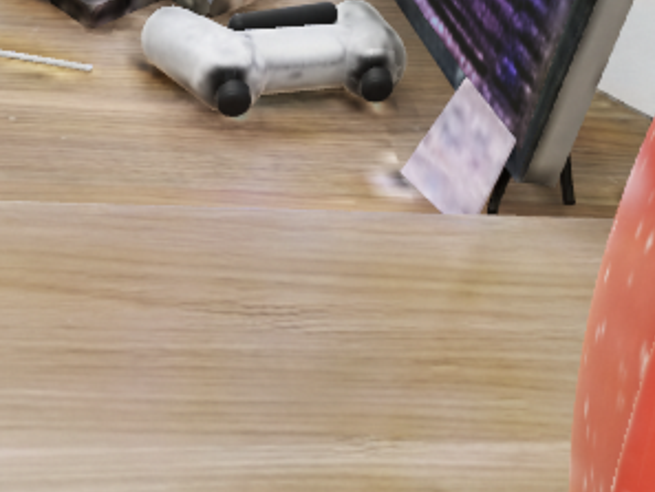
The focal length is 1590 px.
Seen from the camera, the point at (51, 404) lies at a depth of 634 millimeters.
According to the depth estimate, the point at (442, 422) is 657 millimeters from the camera.
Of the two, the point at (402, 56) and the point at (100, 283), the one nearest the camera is the point at (100, 283).
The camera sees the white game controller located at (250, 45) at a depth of 950 millimeters.
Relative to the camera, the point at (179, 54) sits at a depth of 960 millimeters.
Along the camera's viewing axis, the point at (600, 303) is 117 millimeters out.
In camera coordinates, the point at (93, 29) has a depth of 1032 millimeters.
